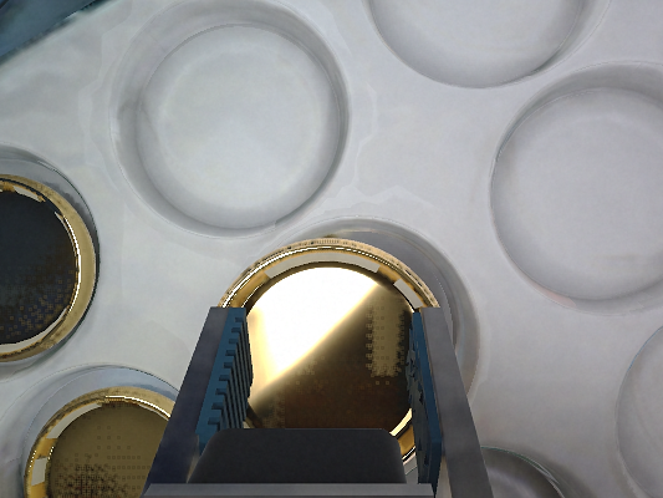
**how far away is the spot at pixel (442, 326) from the camera in this shot
Report lengths in cm.**
14.2 cm.

**Check whether the distance from the camera to the spot at pixel (24, 247) is below 43 cm. Return a boolean.**
True

**Of the spot at pixel (184, 422) and the spot at pixel (149, 443), which is a longer way from the camera?**
The spot at pixel (149, 443).

**Does the spot at pixel (383, 494) appear closer to the camera than the spot at pixel (54, 303) in this picture? Return a boolean.**
True

**How far off is the spot at pixel (16, 463) from whoever took this picture (cm)?**
21.7 cm.

